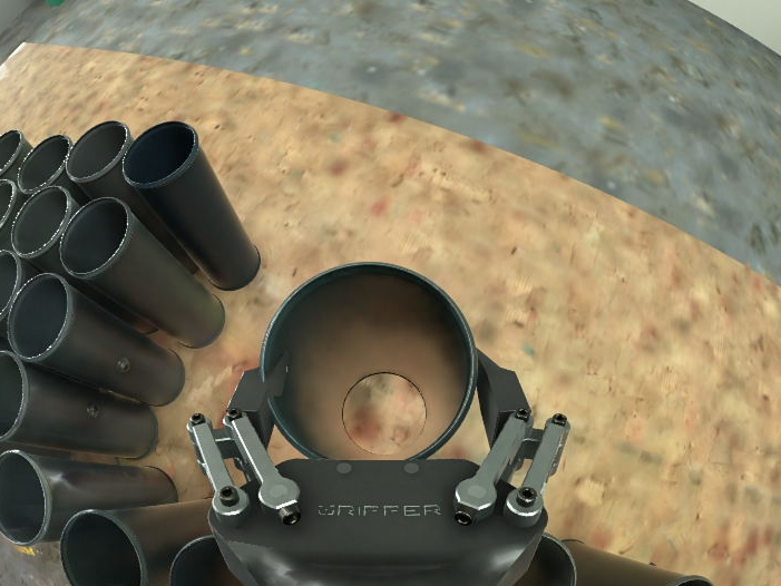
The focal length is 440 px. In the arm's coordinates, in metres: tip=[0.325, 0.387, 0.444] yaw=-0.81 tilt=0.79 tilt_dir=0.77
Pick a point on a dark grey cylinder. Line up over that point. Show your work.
Dark grey cylinder: pixel (56, 400)
Where the gripper would land: (383, 418)
Gap right in the picture ≈ -0.320 m
Gap up in the picture ≈ -0.028 m (measured in the arm's xy plane; from this camera angle, the point appears above the landing spot)
Picture right, in the arm's axes = (cos(yaw), sin(yaw)) = (cos(-0.81), sin(-0.81)) = (0.689, -0.724)
Picture up, in the arm's axes = (-sin(yaw), cos(yaw)) = (0.724, 0.689)
Move = gap right × picture right + gap up × picture up = -0.320 × (0.689, -0.724) + (-0.028) × (0.724, 0.689) = (-0.241, 0.212) m
Target = tip + move = (0.325, 0.387) + (-0.241, 0.212) = (0.084, 0.599) m
Length of the move = √((-0.241)² + 0.212²) = 0.321 m
Already lined up (within 0.02 m)? 0.321 ≥ 0.02, so no
